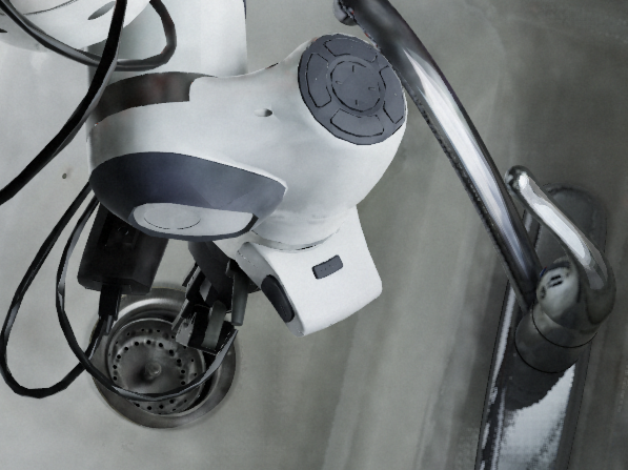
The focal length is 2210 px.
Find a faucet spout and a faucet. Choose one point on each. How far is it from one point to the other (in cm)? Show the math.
Faucet spout: at (394, 33), depth: about 139.7 cm
Faucet: at (515, 447), depth: about 144.0 cm
Gap in the image plane: about 27.8 cm
Depth gap = 144.0 - 139.7 = 4.3 cm
Distance = sqrt(gap in the image plane^2 + depth gap^2) = sqrt(27.8^2 + 4.3^2) = 28.1 cm
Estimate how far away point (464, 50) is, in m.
1.635
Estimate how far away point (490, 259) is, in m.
1.510
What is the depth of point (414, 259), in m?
1.664
